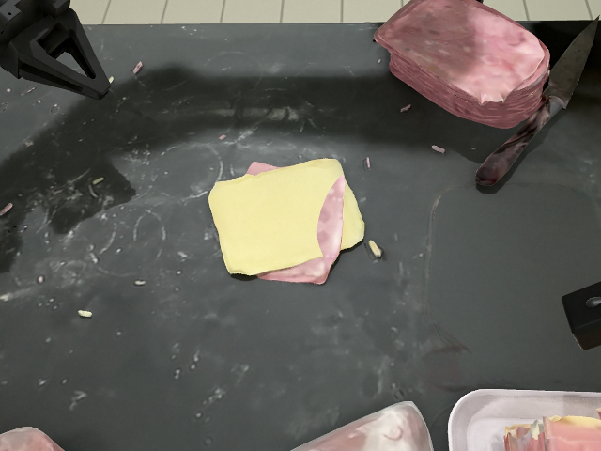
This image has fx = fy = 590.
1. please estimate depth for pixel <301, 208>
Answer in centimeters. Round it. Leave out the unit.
62
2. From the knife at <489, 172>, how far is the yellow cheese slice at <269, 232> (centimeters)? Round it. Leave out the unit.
24
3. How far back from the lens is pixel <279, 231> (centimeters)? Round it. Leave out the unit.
61
